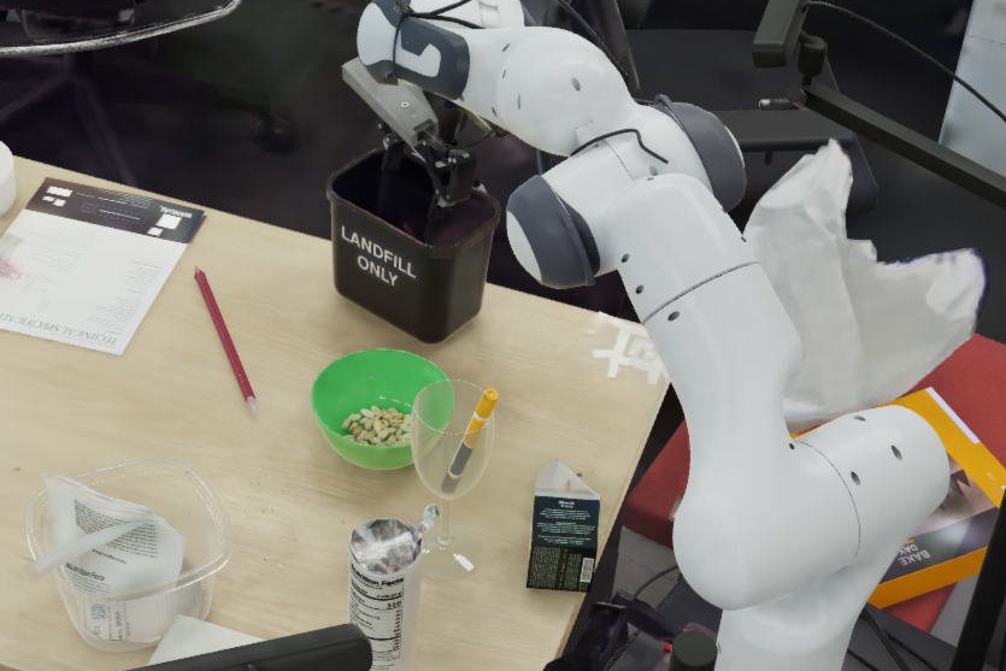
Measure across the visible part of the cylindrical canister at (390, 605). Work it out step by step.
Actual size ≈ 6.7 cm
Edge pixels: (348, 599), (418, 610)
Size in the image = √((418 − 348)² + (610 − 599)²) = 71 px
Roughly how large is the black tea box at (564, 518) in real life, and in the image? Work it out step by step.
Actual size ≈ 13.3 cm
Edge pixels: (559, 590), (568, 468)
Size in the image = √((568 − 559)² + (590 − 468)²) = 122 px
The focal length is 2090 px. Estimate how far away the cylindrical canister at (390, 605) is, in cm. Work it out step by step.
Distance = focal length × actual size ÷ size in the image = 2090 × 6.7 ÷ 71 = 197.2 cm
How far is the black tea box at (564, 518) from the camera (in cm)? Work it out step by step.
Distance = focal length × actual size ÷ size in the image = 2090 × 13.3 ÷ 122 = 227.8 cm
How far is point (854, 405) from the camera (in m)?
2.61
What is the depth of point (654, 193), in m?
1.72
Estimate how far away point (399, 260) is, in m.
2.37
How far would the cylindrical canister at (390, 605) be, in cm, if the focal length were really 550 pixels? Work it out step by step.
Distance = focal length × actual size ÷ size in the image = 550 × 6.7 ÷ 71 = 51.9 cm
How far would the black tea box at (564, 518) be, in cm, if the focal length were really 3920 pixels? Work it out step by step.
Distance = focal length × actual size ÷ size in the image = 3920 × 13.3 ÷ 122 = 427.3 cm
